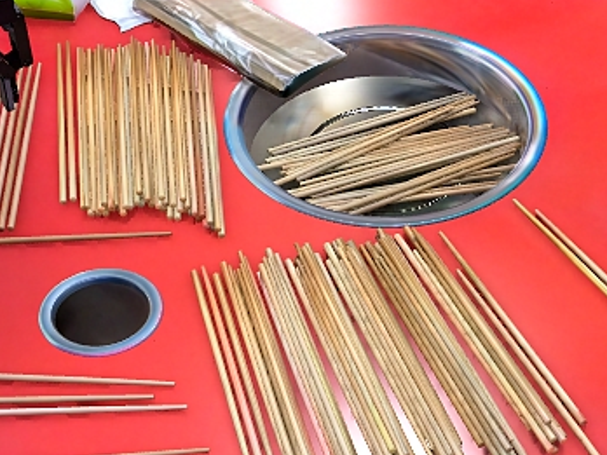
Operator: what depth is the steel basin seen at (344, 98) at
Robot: The steel basin seen at (344, 98) sits about 2.0 meters away.
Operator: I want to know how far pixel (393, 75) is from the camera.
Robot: 2.0 meters, roughly.
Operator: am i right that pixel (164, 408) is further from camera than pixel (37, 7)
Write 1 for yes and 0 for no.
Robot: 0
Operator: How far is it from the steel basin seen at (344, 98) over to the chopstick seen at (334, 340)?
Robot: Close to 0.5 meters.
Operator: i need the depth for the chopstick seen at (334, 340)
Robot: Maybe 1.6 meters.
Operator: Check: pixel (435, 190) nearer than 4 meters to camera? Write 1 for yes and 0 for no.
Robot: 1
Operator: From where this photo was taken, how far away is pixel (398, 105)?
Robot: Approximately 2.0 meters.
